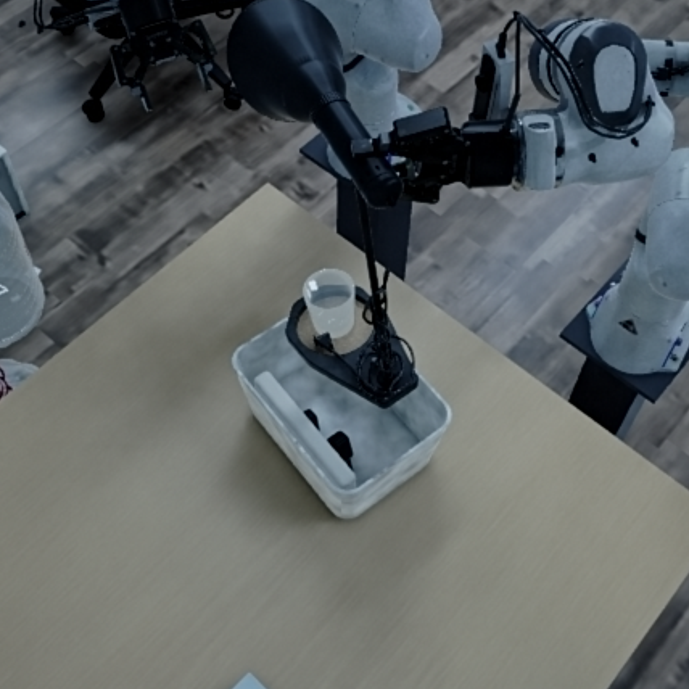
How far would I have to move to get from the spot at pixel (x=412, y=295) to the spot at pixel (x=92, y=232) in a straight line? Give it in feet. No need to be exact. 4 feet
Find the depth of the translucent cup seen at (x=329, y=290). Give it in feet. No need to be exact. 5 feet
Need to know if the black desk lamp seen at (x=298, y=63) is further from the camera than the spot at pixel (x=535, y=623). no
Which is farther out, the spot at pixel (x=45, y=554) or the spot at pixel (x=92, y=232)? the spot at pixel (x=92, y=232)
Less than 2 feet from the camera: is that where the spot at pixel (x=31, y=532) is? no
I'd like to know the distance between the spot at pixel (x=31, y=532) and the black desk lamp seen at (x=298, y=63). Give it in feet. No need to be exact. 3 feet
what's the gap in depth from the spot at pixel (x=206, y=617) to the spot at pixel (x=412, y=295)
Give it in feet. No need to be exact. 1 foot
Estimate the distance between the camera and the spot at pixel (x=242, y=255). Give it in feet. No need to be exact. 6 feet
